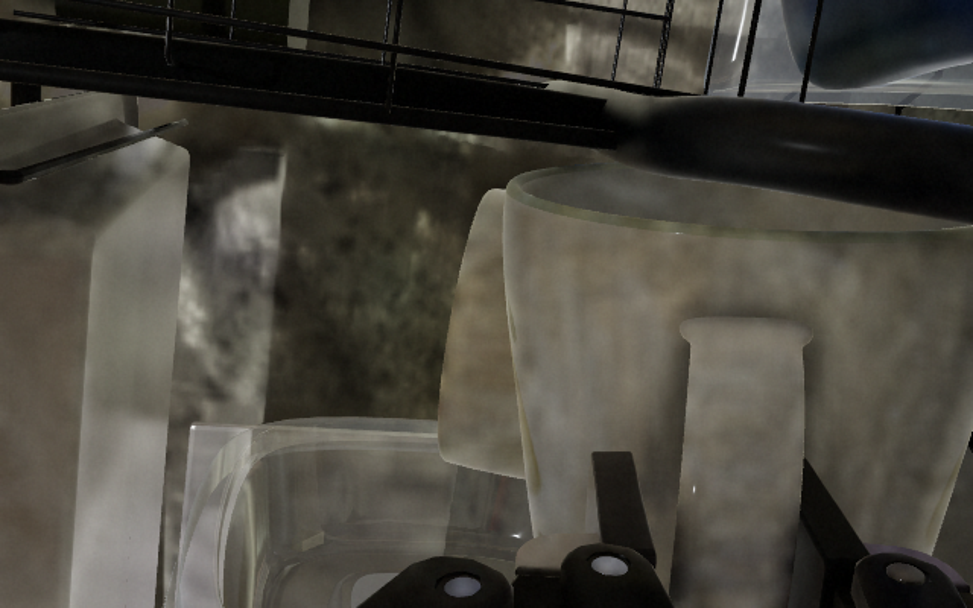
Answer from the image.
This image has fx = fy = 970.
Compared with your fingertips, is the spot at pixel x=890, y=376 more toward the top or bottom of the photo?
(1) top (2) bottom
1
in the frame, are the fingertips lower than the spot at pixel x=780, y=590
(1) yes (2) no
2
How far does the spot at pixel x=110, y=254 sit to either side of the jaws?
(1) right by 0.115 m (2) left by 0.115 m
2
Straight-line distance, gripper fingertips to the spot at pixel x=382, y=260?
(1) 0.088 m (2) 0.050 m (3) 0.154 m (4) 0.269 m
4
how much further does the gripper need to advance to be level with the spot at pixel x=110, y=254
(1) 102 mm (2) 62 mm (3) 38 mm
3
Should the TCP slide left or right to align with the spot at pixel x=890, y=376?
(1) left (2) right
2
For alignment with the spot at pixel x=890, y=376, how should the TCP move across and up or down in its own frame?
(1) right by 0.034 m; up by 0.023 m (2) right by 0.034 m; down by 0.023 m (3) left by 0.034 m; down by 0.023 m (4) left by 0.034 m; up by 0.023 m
1
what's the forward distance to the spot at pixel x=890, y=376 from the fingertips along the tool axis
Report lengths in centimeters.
0.6 cm
